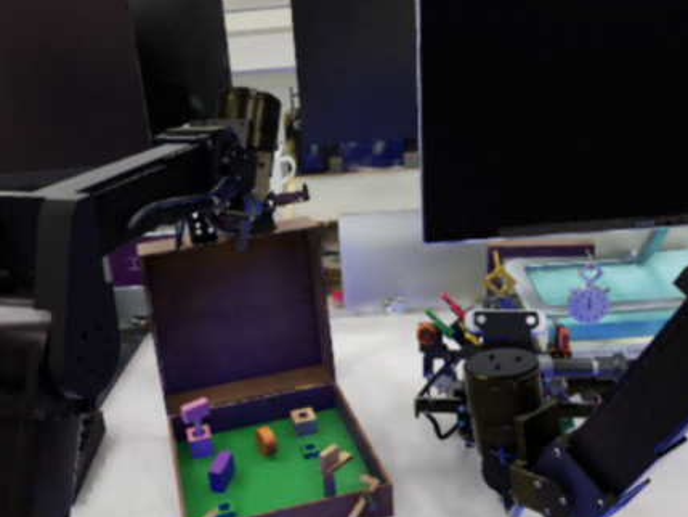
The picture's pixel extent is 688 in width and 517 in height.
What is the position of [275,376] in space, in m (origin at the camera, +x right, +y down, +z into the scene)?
(-0.089, 0.150, 0.974)

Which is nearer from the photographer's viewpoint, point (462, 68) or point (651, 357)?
point (651, 357)

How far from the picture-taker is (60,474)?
0.441 m

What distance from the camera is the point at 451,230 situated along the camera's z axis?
0.955 meters

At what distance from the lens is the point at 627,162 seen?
926 millimetres

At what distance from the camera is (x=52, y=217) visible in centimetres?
41.8

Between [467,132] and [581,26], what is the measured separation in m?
0.165

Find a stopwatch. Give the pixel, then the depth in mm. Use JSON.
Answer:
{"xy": [584, 307], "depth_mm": 840}

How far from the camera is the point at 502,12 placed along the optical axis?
0.847 m

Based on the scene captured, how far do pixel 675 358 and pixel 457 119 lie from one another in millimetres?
467

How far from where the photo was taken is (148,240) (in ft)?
3.717

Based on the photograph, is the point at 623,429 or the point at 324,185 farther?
the point at 324,185

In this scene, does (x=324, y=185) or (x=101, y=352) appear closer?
(x=101, y=352)

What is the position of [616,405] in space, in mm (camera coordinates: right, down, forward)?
(186, 101, 541)

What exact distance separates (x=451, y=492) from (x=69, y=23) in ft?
2.293

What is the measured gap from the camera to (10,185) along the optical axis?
98.7 centimetres

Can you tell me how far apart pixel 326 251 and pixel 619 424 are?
74.7cm

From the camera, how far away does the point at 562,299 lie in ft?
3.268
